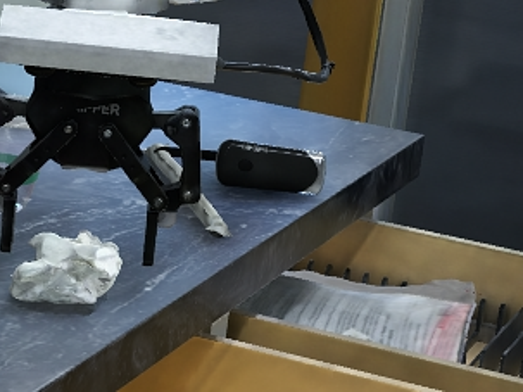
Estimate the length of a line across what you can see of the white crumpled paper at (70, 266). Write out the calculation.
True span ≈ 6.8 cm
Opposite edges: (17, 266), (120, 266)
Span in the image = 120 − 17 = 103 px
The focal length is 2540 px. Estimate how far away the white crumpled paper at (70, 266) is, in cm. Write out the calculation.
Distance = focal length × true span ÷ span in the image = 2540 × 6.8 ÷ 103 = 167.7 cm
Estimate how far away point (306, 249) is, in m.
1.966
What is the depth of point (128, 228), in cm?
184.9
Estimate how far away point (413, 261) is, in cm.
221.3
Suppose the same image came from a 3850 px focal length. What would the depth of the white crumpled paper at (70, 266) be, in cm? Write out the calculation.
Distance = focal length × true span ÷ span in the image = 3850 × 6.8 ÷ 103 = 254.2 cm
